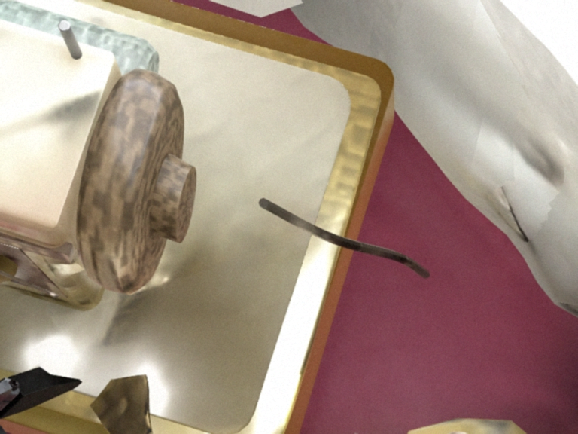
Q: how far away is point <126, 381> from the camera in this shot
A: about 43.7 inches
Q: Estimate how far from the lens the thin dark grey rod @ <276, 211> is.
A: about 42.5 inches
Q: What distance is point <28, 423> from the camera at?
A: about 44.2 inches
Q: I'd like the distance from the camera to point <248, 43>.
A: about 45.7 inches
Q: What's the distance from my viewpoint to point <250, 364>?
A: about 44.0 inches
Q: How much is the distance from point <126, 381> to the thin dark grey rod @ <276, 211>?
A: about 4.8 inches
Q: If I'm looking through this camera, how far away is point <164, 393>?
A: about 44.0 inches
